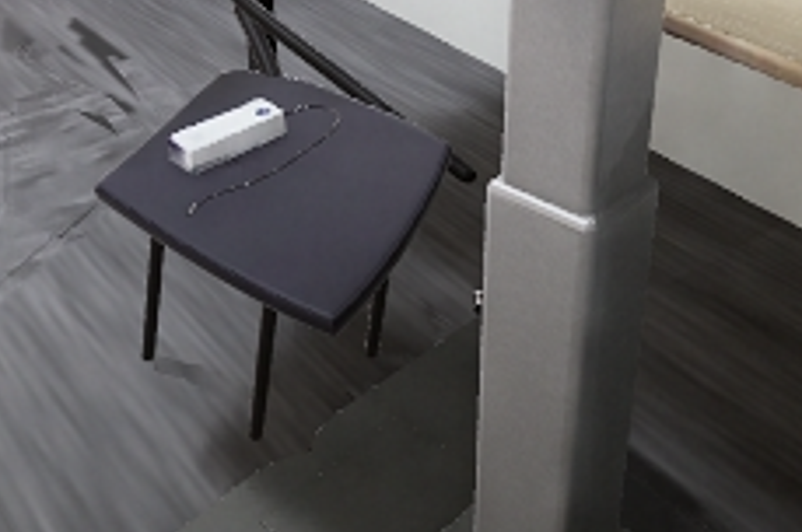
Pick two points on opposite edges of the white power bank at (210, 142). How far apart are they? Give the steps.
Actual size ≈ 16.0 cm
Endpoints: (171, 159), (282, 112)
Apparent size = √((282 - 171)² + (159 - 112)²) = 121 px
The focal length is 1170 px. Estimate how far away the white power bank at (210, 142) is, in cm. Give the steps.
Distance from the camera = focal length · actual size / apparent size = 1170 · 16.0 / 121 = 154.7 cm
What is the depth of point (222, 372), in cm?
180.0
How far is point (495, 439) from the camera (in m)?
1.201
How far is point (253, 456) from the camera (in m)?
1.642
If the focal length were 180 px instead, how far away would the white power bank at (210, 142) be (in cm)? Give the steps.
Distance from the camera = focal length · actual size / apparent size = 180 · 16.0 / 121 = 23.8 cm
